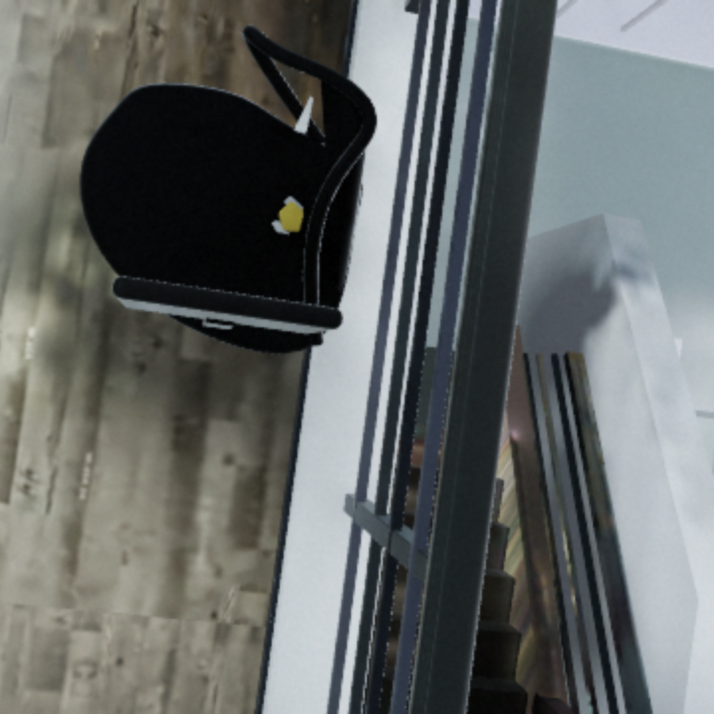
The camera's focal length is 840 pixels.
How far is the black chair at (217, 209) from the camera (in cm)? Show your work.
Physical size ≈ 67.2 cm
Endpoints: (196, 331), (250, 23)
Size in the image = √((250 - 196)² + (331 - 23)²) = 313 px
Distance = focal length × physical size / size in the image = 840 × 67.2 / 313 = 180.3 cm
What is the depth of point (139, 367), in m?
2.34
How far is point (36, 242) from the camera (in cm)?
230.0
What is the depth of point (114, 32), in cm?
233.2
